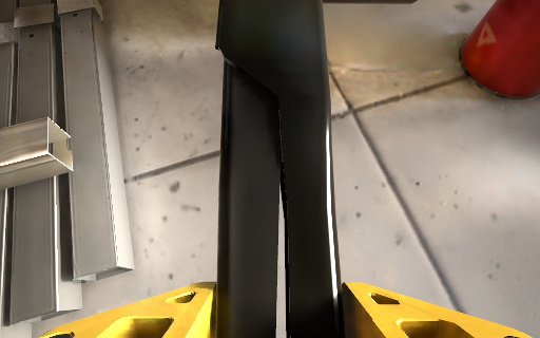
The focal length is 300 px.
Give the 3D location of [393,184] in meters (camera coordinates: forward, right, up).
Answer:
(0.201, 0.082, -0.010)

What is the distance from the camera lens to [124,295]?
0.568 feet

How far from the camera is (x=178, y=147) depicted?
0.687ft

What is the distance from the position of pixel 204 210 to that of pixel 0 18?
20.9 cm

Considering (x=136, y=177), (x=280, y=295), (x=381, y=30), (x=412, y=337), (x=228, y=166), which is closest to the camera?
(x=412, y=337)

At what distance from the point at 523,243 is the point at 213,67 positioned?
0.24 meters

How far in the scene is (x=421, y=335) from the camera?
6.0cm

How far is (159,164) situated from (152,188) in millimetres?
17

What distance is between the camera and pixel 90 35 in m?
0.22

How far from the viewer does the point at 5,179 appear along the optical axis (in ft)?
0.54

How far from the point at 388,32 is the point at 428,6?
1.95 inches

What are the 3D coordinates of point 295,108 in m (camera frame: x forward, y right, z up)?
(0.086, 0.007, 0.017)

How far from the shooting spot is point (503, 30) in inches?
7.81

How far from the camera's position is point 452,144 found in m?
0.21

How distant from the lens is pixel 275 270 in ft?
0.24

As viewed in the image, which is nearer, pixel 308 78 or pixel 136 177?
pixel 308 78

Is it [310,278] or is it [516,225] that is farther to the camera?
[516,225]
